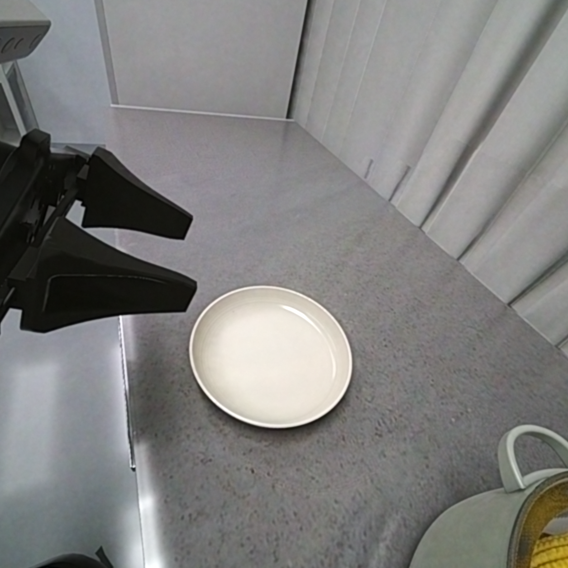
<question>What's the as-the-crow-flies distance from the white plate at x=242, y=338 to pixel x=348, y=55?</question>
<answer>approx. 35.0 inches</answer>
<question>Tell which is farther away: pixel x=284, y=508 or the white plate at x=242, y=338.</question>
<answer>the white plate at x=242, y=338</answer>
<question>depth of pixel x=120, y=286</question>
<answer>approx. 6.1 inches</answer>
